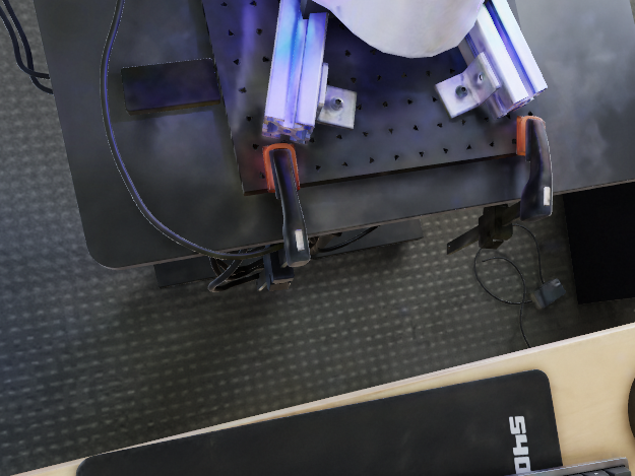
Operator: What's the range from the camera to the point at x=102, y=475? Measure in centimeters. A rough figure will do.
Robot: Roughly 36 cm.
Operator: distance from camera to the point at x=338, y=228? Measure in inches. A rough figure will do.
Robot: Somewhere near 19 in.
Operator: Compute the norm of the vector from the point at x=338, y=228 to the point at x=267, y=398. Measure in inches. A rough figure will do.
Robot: Roughly 30 in in a straight line.
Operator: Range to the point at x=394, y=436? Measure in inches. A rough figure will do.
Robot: It's about 16 in away.
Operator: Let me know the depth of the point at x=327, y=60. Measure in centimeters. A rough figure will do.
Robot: Maybe 49 cm.
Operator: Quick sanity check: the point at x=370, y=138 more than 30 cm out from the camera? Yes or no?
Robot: Yes
